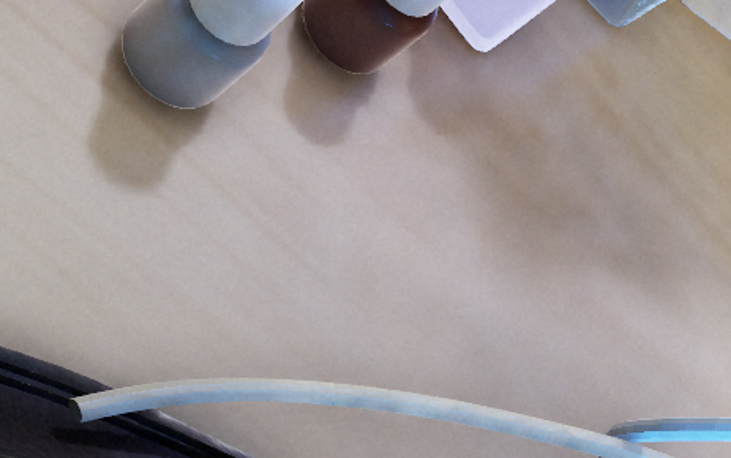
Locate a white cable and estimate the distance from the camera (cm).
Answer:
(485, 420), 21.9 cm

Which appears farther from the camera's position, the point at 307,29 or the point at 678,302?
the point at 678,302

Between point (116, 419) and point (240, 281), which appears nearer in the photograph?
point (116, 419)

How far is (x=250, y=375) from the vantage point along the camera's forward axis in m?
0.24

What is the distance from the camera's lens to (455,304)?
26.9 centimetres

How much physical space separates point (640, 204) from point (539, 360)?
0.05 m

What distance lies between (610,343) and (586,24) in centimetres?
7.7

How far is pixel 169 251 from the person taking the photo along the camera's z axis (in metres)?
0.24

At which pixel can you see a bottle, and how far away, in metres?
(191, 49), 0.233 metres

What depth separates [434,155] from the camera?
28.1 centimetres

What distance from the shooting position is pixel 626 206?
1.015ft

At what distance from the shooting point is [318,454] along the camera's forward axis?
0.780ft

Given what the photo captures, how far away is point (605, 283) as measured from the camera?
296 millimetres

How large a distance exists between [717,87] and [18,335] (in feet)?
0.64

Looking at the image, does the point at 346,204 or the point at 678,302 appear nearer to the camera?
the point at 346,204

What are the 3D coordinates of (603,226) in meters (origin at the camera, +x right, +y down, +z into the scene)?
(0.049, 0.000, 0.302)

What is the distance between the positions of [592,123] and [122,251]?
123 millimetres

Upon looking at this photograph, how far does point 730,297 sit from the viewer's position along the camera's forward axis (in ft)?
1.04

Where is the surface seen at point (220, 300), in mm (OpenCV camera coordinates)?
(-23, 12, 238)
